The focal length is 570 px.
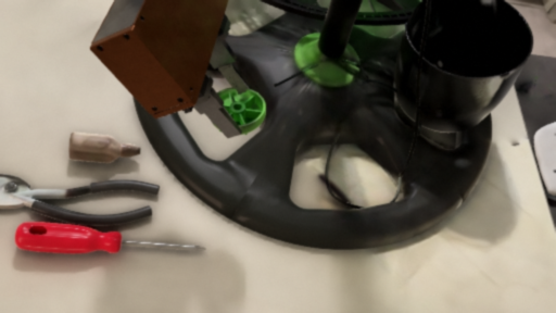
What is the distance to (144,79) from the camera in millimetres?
455

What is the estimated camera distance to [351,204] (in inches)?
28.08

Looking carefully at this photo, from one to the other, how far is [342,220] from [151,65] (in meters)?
0.33

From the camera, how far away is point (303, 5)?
82.6 centimetres

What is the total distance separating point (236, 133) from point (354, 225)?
21.2 centimetres

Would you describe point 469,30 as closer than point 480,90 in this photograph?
No

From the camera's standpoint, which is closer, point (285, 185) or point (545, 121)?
point (285, 185)

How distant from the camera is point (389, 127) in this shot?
2.481 ft

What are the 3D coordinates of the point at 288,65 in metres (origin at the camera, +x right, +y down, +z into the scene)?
(0.014, -0.121, 0.765)

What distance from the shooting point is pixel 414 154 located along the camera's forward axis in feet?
2.46

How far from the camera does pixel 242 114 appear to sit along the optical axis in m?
0.58

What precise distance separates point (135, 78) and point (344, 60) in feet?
1.22

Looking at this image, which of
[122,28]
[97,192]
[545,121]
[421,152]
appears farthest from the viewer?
[545,121]

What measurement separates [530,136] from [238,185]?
0.83m

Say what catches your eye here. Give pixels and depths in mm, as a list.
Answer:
- red screwdriver (48,235): 593 mm
- small beige bottle (111,148): 663 mm
- pliers (13,187): 631 mm

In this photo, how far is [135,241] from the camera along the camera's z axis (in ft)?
2.05

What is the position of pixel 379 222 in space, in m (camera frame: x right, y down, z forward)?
(0.122, 0.079, 0.692)

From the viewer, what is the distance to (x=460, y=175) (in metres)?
0.75
